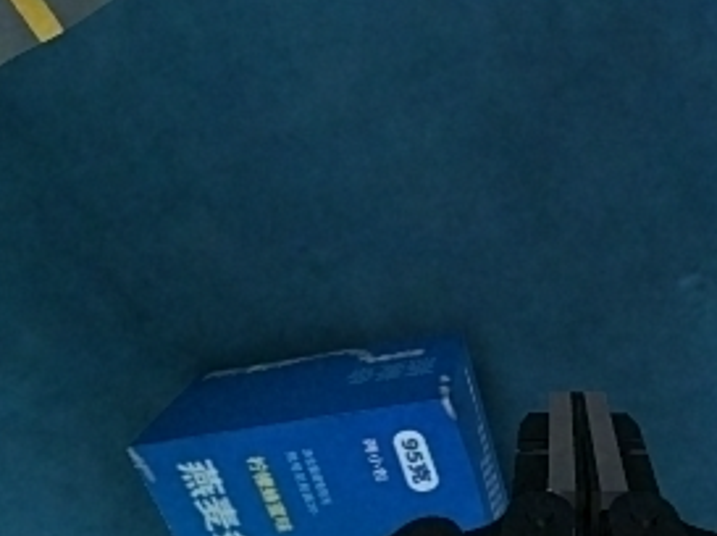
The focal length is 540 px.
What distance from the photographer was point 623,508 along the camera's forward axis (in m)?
0.087

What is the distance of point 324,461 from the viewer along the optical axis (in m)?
0.186

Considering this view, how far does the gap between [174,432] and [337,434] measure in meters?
0.051

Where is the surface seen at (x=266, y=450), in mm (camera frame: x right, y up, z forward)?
(-19, -53, 190)

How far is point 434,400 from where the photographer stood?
0.167 metres

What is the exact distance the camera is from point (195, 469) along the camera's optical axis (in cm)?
20.0

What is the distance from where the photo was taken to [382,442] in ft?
0.582

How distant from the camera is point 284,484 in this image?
0.635ft

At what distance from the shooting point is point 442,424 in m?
0.169

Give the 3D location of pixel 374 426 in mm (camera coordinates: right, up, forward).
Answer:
(11, -46, 176)

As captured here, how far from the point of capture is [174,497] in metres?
0.207

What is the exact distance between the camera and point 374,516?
0.190 m

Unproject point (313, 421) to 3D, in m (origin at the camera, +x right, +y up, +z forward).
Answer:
(-0.006, -0.044, 0.181)
